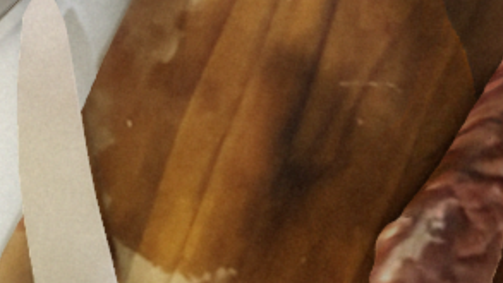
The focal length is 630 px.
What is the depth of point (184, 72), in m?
0.30
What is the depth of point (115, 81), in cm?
29.9
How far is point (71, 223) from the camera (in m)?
0.28
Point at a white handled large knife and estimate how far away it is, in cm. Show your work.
Pixel: (43, 102)
Opposite edges: (18, 170), (87, 156)
Apparent size = sqrt((87 - 18)^2 + (170 - 156)^2) = 70 px
Real size: about 3.2 cm
Distance from the camera = focal length * real size / apparent size = 630 * 3.2 / 70 = 28.8 cm
